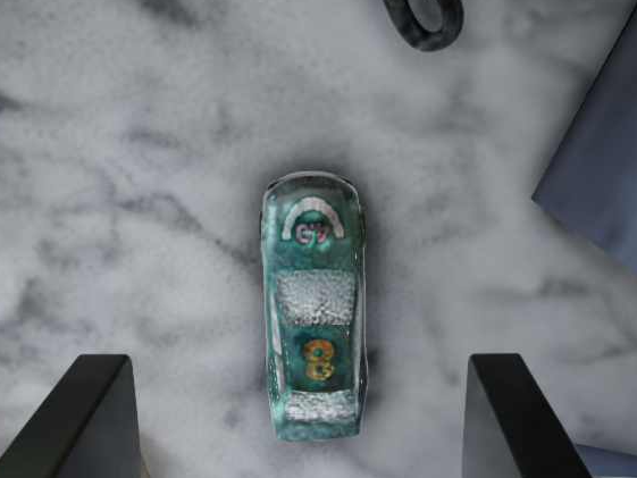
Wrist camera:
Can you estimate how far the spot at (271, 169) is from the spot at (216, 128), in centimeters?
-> 1.7 cm.
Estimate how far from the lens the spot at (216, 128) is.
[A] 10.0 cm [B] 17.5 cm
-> B
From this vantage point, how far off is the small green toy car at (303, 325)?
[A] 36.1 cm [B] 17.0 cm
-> B
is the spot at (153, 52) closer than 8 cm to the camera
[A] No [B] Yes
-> A
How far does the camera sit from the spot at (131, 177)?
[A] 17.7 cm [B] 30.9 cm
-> A
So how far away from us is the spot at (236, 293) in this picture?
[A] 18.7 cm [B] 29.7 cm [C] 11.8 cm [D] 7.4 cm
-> A
